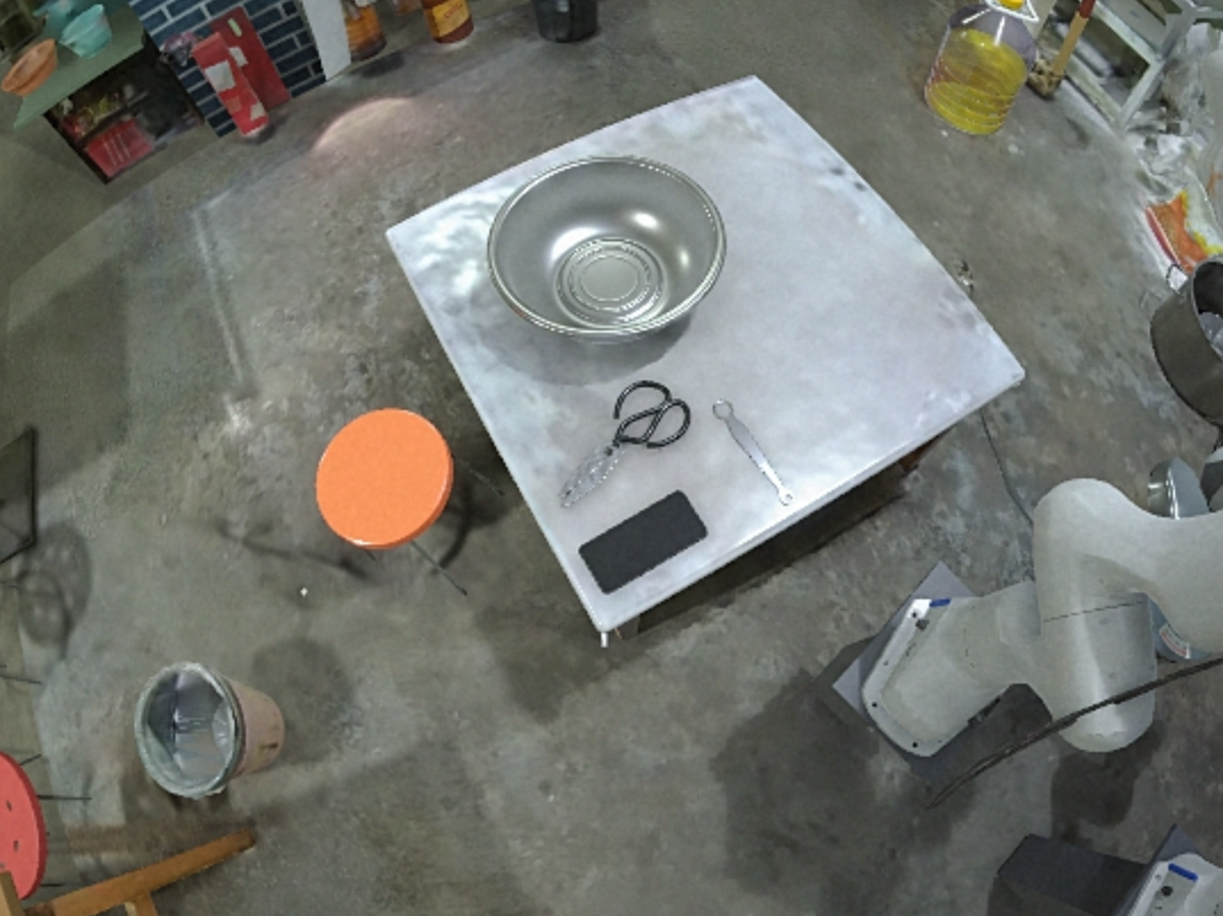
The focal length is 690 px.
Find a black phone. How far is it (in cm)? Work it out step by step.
Pixel: (668, 532)
Opposite edges: (590, 572), (696, 510)
Span in the image = sqrt((696 - 590)^2 + (572 - 510)^2) = 123 px
Physical span ≈ 16.6 cm
Distance = focal length * physical span / span in the image = 690 * 16.6 / 123 = 93.1 cm
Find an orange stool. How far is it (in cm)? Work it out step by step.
Pixel: (395, 472)
Opposite edges: (384, 549), (433, 426)
Span in the image = sqrt((433 - 384)^2 + (549 - 426)^2) = 132 px
Physical span ≈ 22.5 cm
Distance = focal length * physical span / span in the image = 690 * 22.5 / 132 = 117.6 cm
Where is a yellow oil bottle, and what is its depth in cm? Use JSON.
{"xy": [989, 53], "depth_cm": 138.6}
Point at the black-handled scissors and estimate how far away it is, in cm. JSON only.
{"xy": [593, 465], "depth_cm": 95.8}
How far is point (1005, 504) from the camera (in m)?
1.394
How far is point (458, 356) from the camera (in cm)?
102.9
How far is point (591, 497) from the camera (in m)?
0.956
